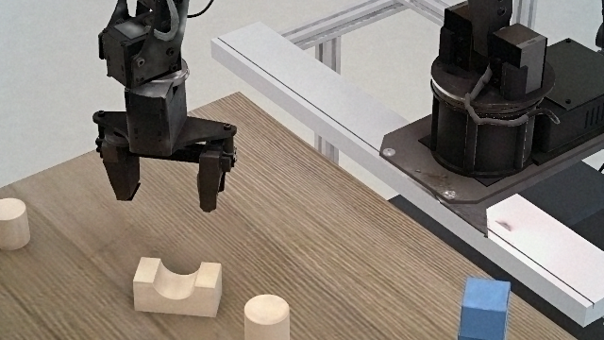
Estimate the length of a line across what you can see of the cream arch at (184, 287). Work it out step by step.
True span ≈ 6.7 cm
Edge pixels: (133, 283), (221, 290)
Span in pixels = sqrt((221 - 133)^2 + (290 - 283)^2) = 88 px
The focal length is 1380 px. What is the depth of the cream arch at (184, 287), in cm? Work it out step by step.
Depth = focal length * true span / span in pixels = 1380 * 6.7 / 88 = 105.1 cm
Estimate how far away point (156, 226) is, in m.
1.116
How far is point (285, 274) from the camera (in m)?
1.067
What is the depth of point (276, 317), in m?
0.893
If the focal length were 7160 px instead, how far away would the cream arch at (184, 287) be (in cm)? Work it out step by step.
Depth = focal length * true span / span in pixels = 7160 * 6.7 / 88 = 545.1 cm
